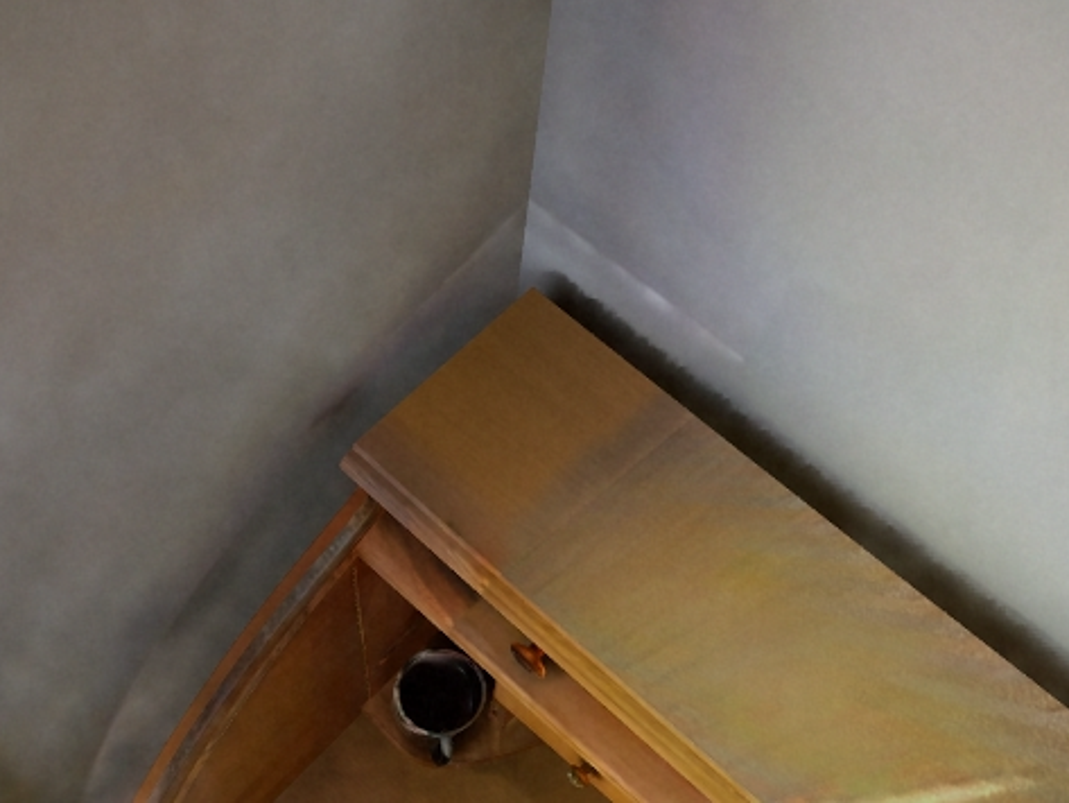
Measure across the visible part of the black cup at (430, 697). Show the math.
Actual size ~ 7.8 cm
Opposite edges: (397, 677), (472, 723)
Size in pixels = sqrt((472 - 397)**2 + (723 - 677)**2) = 88 px
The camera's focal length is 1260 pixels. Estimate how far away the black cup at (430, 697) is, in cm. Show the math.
Depth = focal length * actual size / size in pixels = 1260 * 7.8 / 88 = 111.7 cm
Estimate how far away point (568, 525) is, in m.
0.853
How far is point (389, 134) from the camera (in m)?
0.727
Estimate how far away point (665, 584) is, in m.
0.838
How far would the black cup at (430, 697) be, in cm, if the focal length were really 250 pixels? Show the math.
Depth = focal length * actual size / size in pixels = 250 * 7.8 / 88 = 22.2 cm
